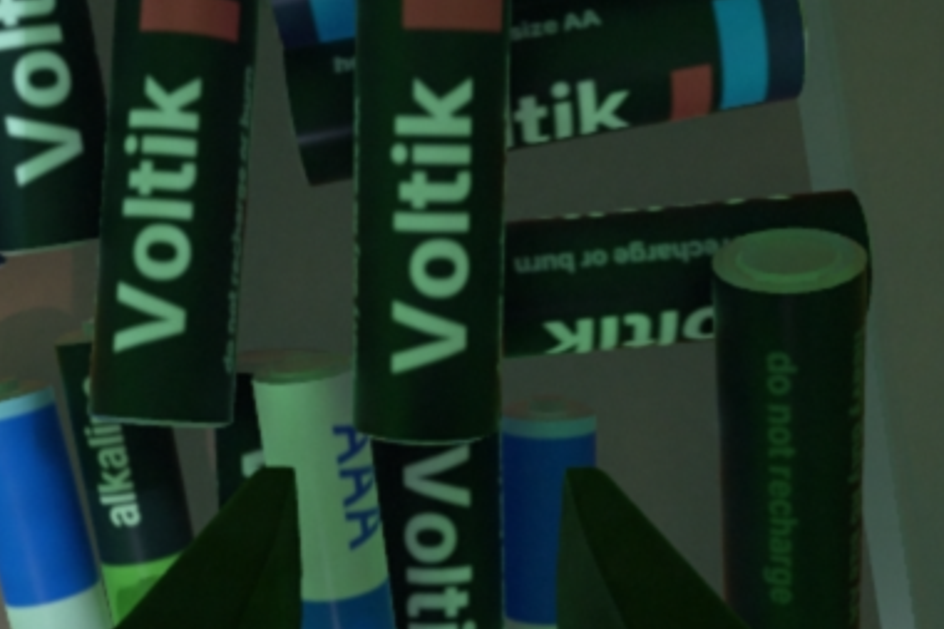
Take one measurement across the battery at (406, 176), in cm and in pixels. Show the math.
True size ≈ 1.4 cm
Endpoints: (353, 176), (506, 178)
Apparent size = √((506 - 353)² + (178 - 176)²) = 153 px
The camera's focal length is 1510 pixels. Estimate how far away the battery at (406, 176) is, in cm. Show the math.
Distance from the camera = focal length · true size / apparent size = 1510 · 1.4 / 153 = 13.8 cm
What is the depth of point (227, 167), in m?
0.144
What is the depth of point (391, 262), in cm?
13.4
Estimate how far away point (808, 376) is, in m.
0.137
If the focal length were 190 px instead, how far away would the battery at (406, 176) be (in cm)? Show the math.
Distance from the camera = focal length · true size / apparent size = 190 · 1.4 / 153 = 1.7 cm
